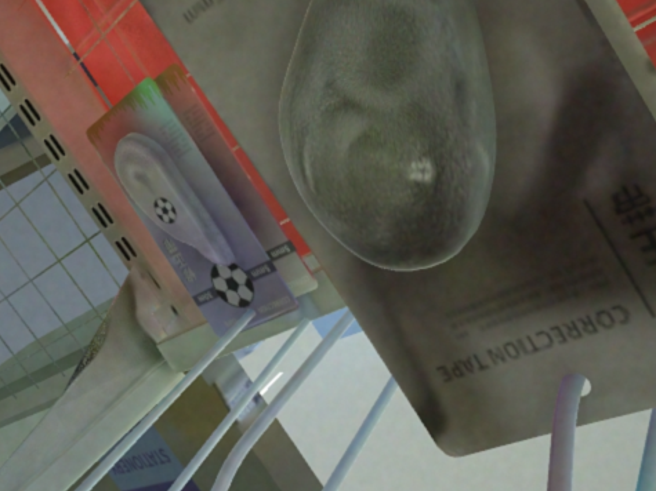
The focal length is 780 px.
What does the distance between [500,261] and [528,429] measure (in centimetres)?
4.9

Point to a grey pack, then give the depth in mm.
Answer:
(493, 192), 190 mm

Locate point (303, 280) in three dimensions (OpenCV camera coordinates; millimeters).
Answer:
(-16, 22, 487)

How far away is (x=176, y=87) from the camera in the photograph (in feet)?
1.532

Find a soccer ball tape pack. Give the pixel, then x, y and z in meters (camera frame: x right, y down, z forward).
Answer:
[153,159], at (-0.102, -0.051, 0.455)

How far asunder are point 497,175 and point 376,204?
0.029m

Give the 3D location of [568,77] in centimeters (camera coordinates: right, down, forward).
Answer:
(5.2, -3.6, 17.2)

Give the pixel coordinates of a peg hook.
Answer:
(569, 399)

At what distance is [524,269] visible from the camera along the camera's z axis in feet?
0.640

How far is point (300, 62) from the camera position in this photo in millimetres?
182

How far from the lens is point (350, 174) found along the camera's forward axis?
18.9 centimetres

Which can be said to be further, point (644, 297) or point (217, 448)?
point (217, 448)

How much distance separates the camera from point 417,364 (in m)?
0.220

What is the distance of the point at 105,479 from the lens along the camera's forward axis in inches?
34.56

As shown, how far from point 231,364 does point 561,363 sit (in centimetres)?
54.8

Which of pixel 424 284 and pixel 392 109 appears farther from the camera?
pixel 424 284

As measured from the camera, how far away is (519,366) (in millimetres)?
206

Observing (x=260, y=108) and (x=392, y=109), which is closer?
(x=392, y=109)

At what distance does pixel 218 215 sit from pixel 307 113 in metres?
0.284

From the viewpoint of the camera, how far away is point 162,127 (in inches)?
17.87
